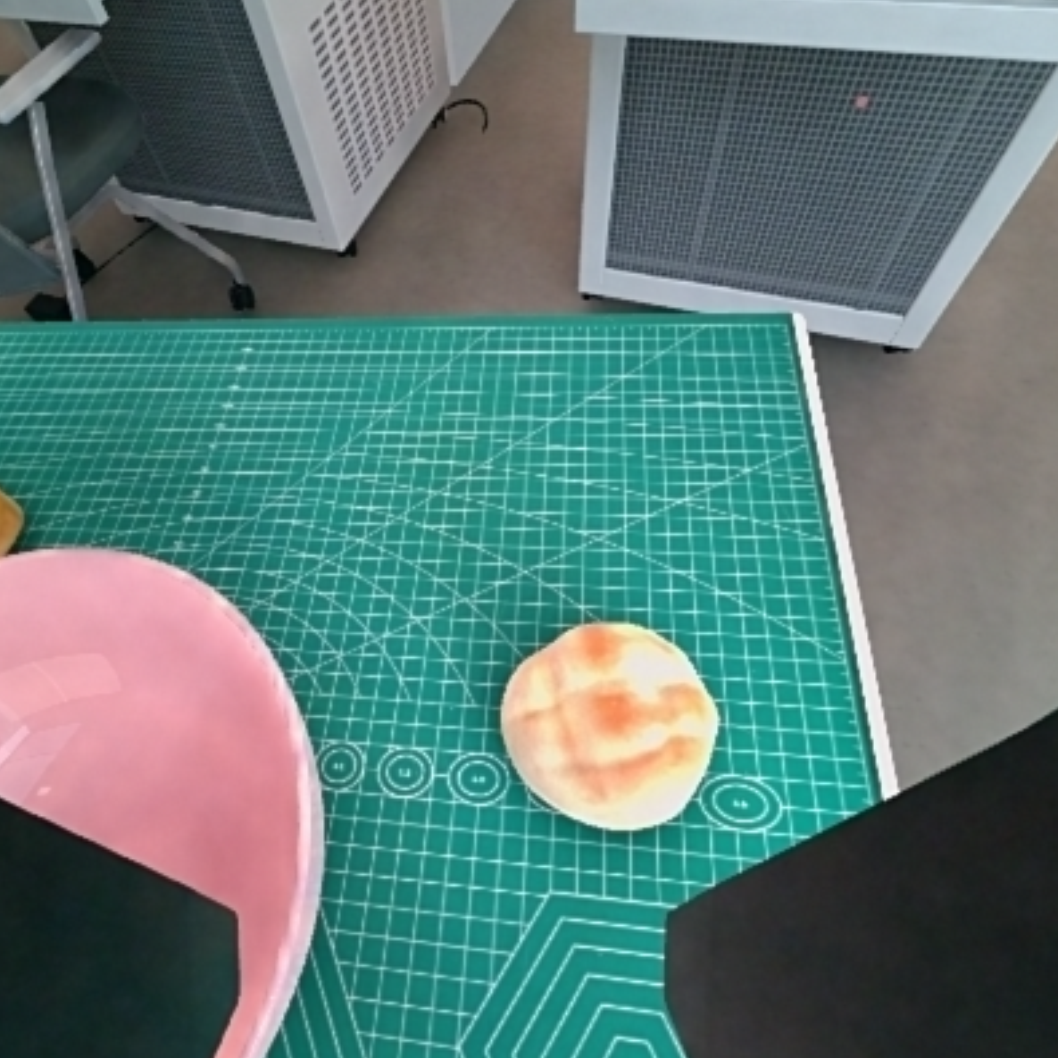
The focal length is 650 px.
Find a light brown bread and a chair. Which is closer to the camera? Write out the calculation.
Light brown bread: at (582, 751), depth ≈ 23.0 cm
Chair: at (36, 121), depth ≈ 93.7 cm
Compare the depths: 23.0 < 93.7
Closer: light brown bread
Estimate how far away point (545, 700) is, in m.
0.24
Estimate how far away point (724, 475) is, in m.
0.33
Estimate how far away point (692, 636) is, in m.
0.29
